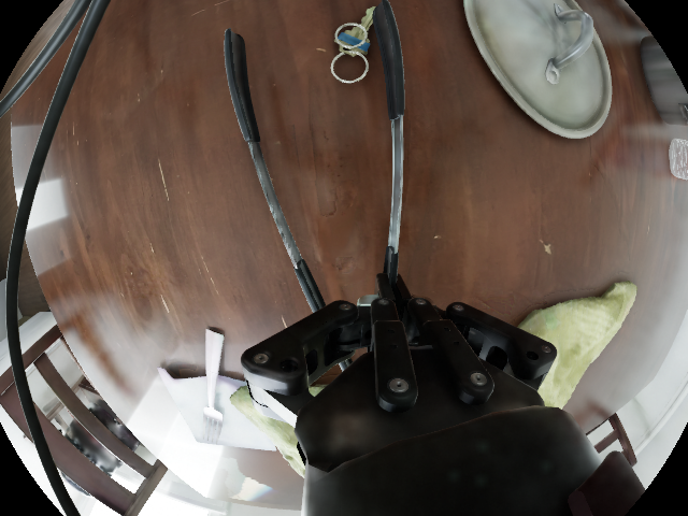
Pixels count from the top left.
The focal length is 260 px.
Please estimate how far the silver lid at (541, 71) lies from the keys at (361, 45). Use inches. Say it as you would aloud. Six inches.
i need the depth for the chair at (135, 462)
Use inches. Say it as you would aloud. Thirteen inches.
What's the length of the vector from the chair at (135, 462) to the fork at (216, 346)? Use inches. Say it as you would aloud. Twenty-one inches.
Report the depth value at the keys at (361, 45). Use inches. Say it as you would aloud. Six inches.
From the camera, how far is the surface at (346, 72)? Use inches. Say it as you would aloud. Six inches.
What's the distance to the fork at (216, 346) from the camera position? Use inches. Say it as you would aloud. Nine inches.
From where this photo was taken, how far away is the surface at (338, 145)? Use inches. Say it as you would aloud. Seven inches.
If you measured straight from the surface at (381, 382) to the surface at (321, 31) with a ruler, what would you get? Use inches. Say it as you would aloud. Eight inches.
